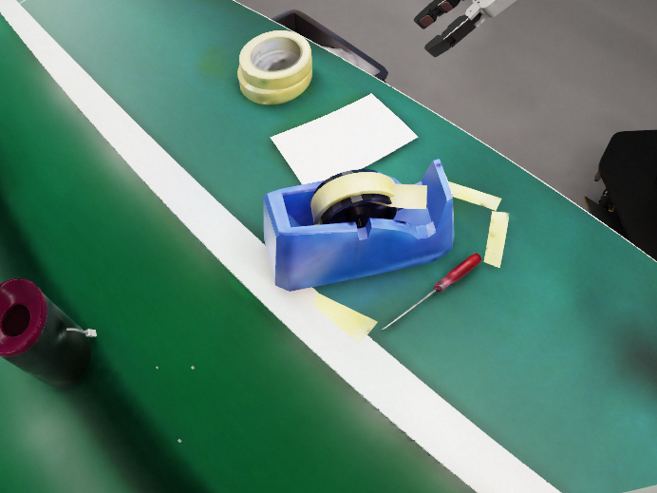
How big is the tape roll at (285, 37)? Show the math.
Real span ≈ 9.7 cm
Edge pixels: (240, 67), (311, 53)
Span in the image = sqrt((311 - 240)^2 + (67 - 53)^2) = 72 px
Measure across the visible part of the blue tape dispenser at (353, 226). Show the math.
Real span ≈ 18.0 cm
Edge pixels: (266, 244), (452, 206)
Span in the image = sqrt((452 - 266)^2 + (244 - 206)^2) = 190 px
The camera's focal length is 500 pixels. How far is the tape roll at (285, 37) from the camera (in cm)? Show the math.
Distance from the camera = focal length * real span / span in the image = 500 * 9.7 / 72 = 67.4 cm
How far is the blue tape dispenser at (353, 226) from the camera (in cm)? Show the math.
Distance from the camera = focal length * real span / span in the image = 500 * 18.0 / 190 = 47.4 cm
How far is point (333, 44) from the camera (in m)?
1.373
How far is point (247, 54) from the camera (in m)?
0.659
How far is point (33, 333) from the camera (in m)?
0.365
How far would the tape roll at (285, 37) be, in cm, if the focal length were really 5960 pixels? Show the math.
Distance from the camera = focal length * real span / span in the image = 5960 * 9.7 / 72 = 802.9 cm
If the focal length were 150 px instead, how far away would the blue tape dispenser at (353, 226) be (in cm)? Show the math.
Distance from the camera = focal length * real span / span in the image = 150 * 18.0 / 190 = 14.2 cm
